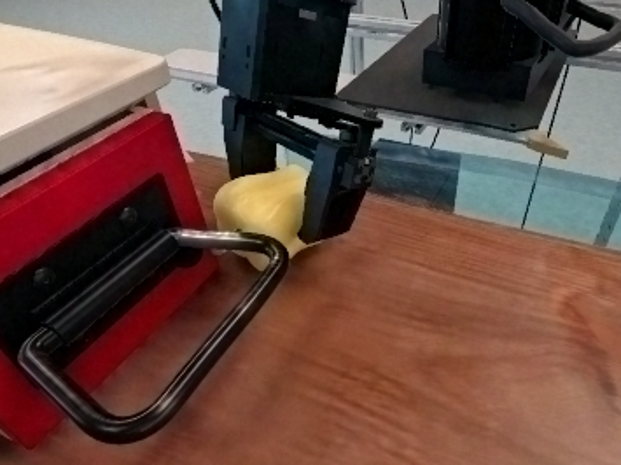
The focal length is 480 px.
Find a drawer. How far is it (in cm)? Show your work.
Location: (72, 299)
Endpoints: (6, 183), (140, 440)
Apparent size = sqrt((140 - 6)^2 + (440 - 183)^2) = 290 px
Physical size ≈ 9.6 cm
Depth = focal length * physical size / apparent size = 480 * 9.6 / 290 = 15.9 cm
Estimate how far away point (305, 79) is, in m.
0.203
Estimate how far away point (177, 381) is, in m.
0.153
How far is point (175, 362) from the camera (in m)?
0.211
